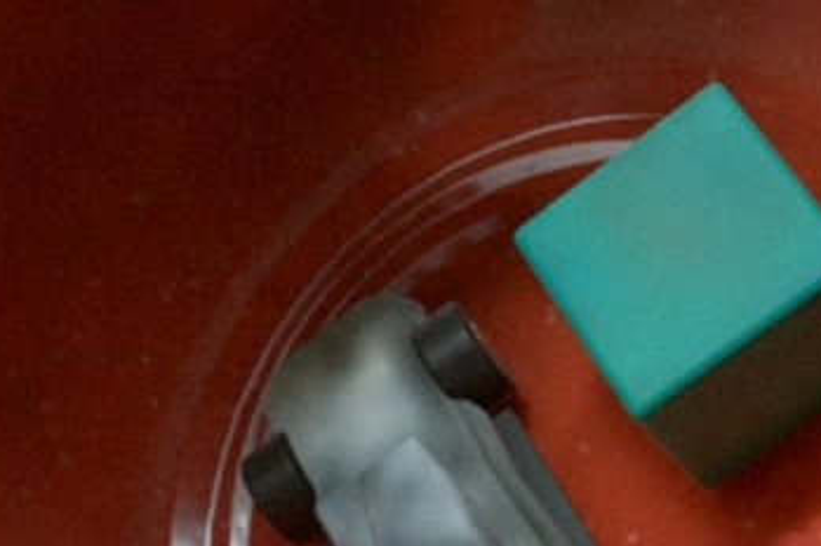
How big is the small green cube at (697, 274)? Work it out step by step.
Actual size ≈ 3.4 cm
Edges: (611, 159), (808, 422)
Apparent size = √((808 - 611)² + (422 - 159)²) = 329 px
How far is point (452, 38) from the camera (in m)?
0.202
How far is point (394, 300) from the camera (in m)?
0.196
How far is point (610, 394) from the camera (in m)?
0.191
